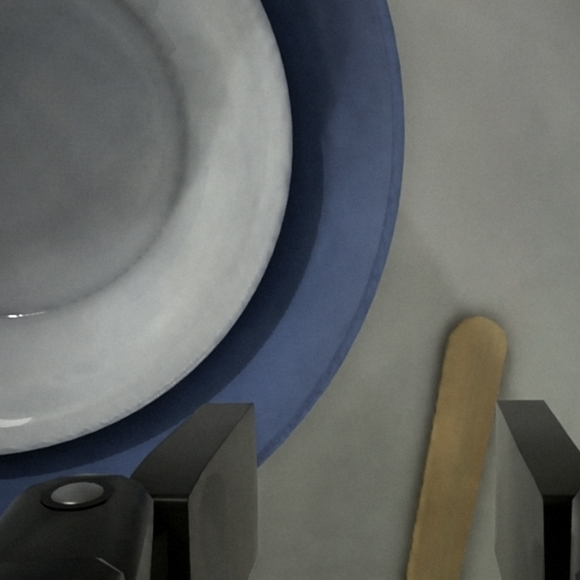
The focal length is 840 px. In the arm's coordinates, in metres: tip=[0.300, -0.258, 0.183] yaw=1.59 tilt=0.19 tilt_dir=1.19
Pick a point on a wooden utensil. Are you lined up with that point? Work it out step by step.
Wooden utensil: at (468, 447)
Going straight down, the gripper lands at: (312, 309)
Gap right in the picture ≈ 0.043 m
Gap up in the picture ≈ -0.040 m
Picture right, in the arm's axes = (cos(yaw), sin(yaw)) = (cos(1.59), sin(1.59)) = (-0.019, 1.000)
Picture up, in the arm's axes = (-sin(yaw), cos(yaw)) = (-1.000, -0.019)
Move = gap right · picture right + gap up · picture up = 0.043 · (-0.019, 1.000) + (-0.040) · (-1.000, -0.019) = (0.039, 0.044) m
Target = tip + move = (0.300, -0.258) + (0.039, 0.044) = (0.339, -0.214) m
Distance to move = √(0.039² + 0.044²) = 0.059 m
Lined up (within 0.02 m)? 0.059 ≥ 0.02, so no
